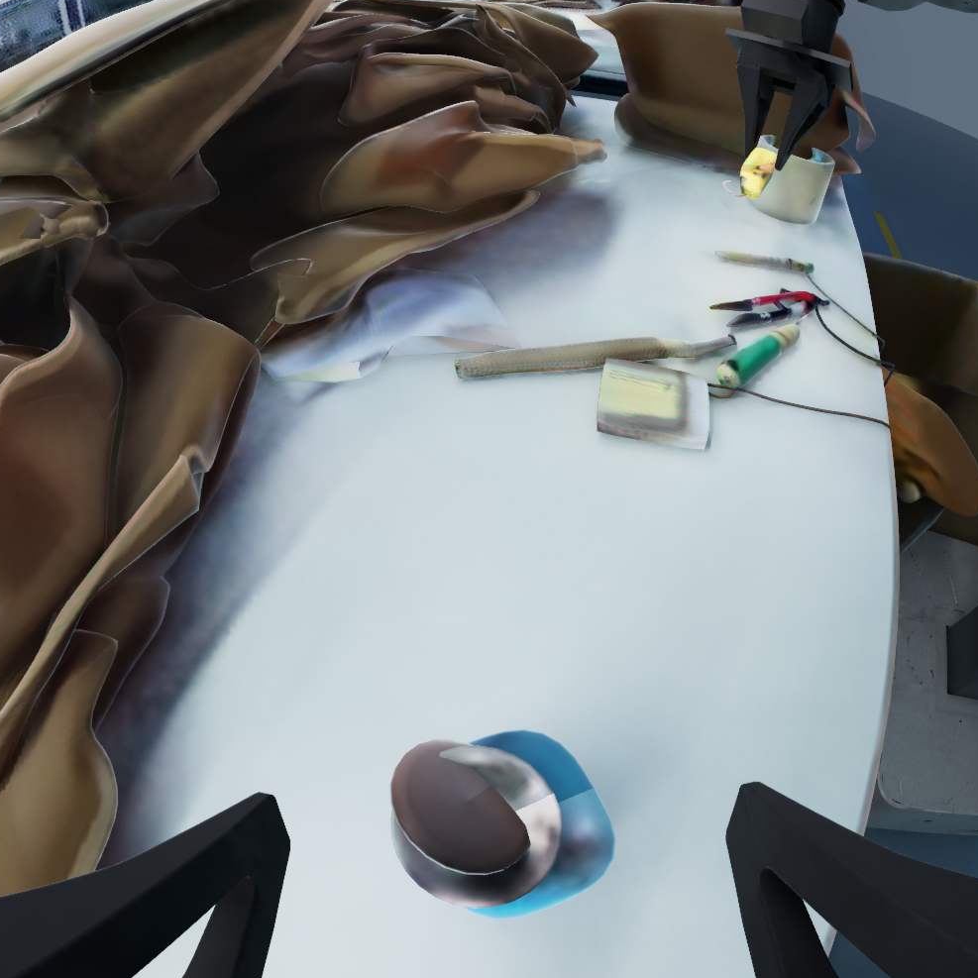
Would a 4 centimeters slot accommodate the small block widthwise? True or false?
False
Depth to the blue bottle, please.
Looks like 9.6 centimeters.
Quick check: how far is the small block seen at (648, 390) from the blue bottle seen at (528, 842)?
About 27.2 centimeters.
